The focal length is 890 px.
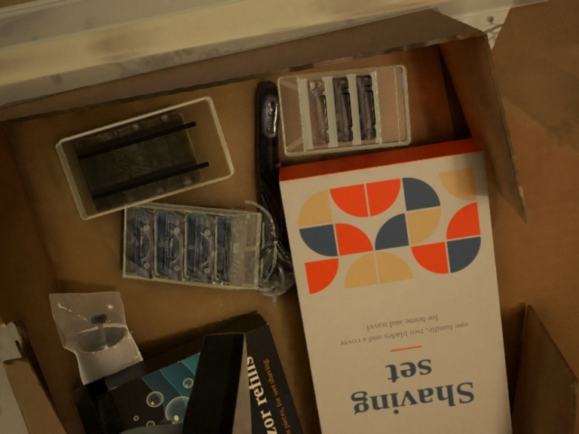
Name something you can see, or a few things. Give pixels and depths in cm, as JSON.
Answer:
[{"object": "white shaving set box", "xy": [417, 236], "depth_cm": 48.4}, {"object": "black razor", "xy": [268, 114], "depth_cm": 49.7}, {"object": "clear razor cartridge pack", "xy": [154, 229], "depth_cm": 50.4}, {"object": "small clear plastic packet", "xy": [78, 320], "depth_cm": 50.3}]

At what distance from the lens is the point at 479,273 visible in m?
0.489

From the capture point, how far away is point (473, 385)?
50.8 centimetres

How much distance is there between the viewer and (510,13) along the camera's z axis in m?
0.497

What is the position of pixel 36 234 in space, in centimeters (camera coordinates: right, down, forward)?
(-14.5, 1.0, 51.5)

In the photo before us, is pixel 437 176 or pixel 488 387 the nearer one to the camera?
pixel 437 176

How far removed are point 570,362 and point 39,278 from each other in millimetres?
316

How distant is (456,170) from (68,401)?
0.246 meters

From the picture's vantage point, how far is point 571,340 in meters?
0.533

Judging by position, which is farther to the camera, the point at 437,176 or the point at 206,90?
the point at 206,90

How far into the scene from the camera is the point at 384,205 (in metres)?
0.479

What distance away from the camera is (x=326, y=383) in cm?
50.8

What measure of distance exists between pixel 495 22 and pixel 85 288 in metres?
0.284

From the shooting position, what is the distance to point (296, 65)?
1.321 ft

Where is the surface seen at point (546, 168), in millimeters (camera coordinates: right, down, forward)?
(149, -28, 513)

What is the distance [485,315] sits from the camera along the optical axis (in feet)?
1.627

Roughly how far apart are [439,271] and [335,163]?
0.083 meters

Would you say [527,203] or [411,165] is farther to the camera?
[527,203]
